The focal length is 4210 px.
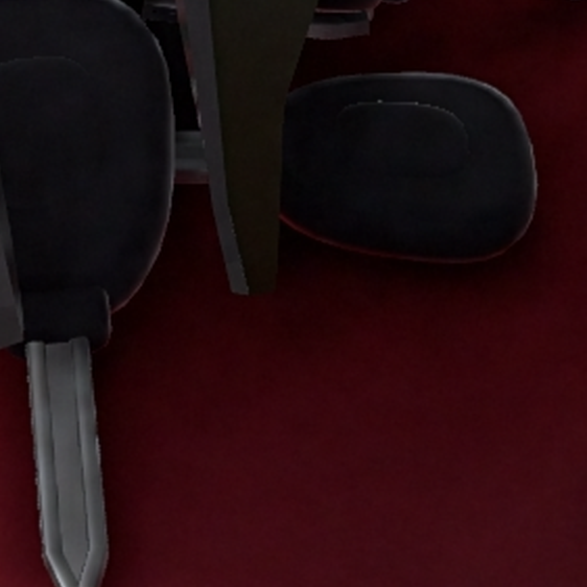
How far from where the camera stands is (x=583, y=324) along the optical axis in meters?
0.471

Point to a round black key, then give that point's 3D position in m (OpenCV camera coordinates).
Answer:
(471,145), at (0.020, -0.017, 0.481)

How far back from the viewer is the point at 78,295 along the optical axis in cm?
45.5

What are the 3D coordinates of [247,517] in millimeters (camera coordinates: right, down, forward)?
(-5, 24, 448)

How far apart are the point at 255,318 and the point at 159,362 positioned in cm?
1.3

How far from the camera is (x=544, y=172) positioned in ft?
1.614

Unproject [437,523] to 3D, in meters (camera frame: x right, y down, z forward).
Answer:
(0.015, 0.024, 0.448)

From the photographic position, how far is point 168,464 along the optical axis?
0.453 metres

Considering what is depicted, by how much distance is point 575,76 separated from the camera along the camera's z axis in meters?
0.504

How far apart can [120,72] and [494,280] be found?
49 mm

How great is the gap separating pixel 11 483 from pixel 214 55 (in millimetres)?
59

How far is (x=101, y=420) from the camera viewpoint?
0.458 metres

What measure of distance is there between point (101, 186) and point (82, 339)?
0.064 feet

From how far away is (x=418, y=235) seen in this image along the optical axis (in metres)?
0.473

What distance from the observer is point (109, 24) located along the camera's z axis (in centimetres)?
48.0
